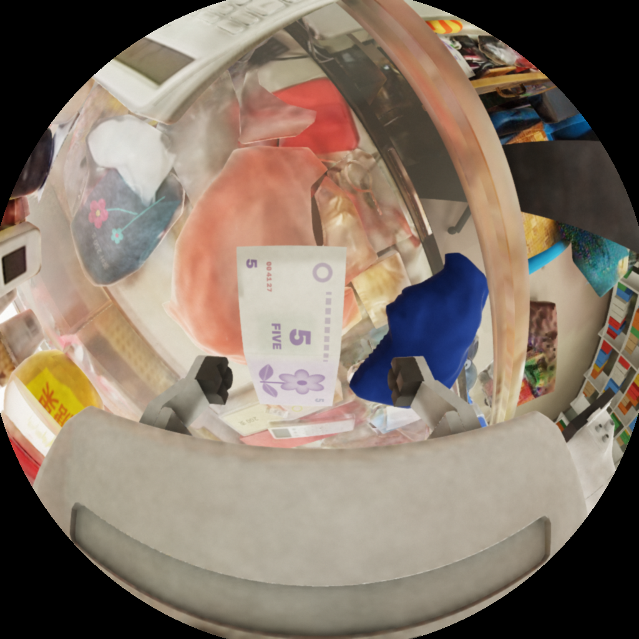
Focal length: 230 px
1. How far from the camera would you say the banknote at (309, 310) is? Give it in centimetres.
It's about 13.5cm away.
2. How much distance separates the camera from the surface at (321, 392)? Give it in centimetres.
It's 17.4cm away.
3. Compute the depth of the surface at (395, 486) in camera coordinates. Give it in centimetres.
Somewhere near 4.5cm.
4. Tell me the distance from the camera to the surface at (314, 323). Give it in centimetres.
13.8cm from the camera.
